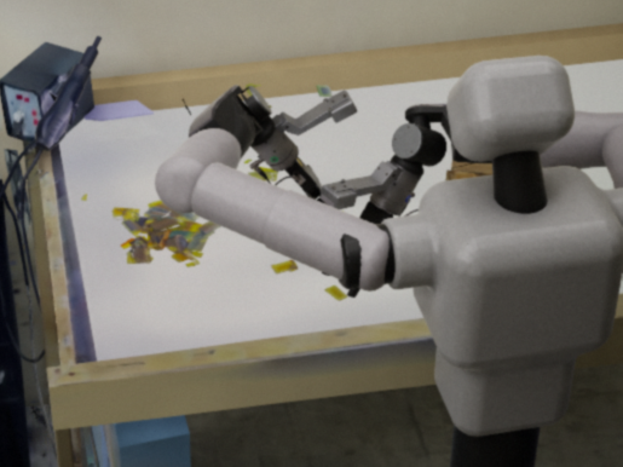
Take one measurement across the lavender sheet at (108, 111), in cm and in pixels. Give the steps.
Actual span ≈ 11.6 cm
Endpoints: (87, 114), (146, 107)
Apparent span = √((146 - 87)² + (114 - 107)²) = 59 px
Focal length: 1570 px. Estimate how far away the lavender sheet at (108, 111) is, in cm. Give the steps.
Depth = focal length × actual span / apparent span = 1570 × 11.6 / 59 = 308.7 cm
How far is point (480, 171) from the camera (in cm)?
276.1
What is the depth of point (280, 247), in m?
2.201
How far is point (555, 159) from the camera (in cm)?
249.5
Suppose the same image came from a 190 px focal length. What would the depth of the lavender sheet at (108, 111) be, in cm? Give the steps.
Depth = focal length × actual span / apparent span = 190 × 11.6 / 59 = 37.4 cm
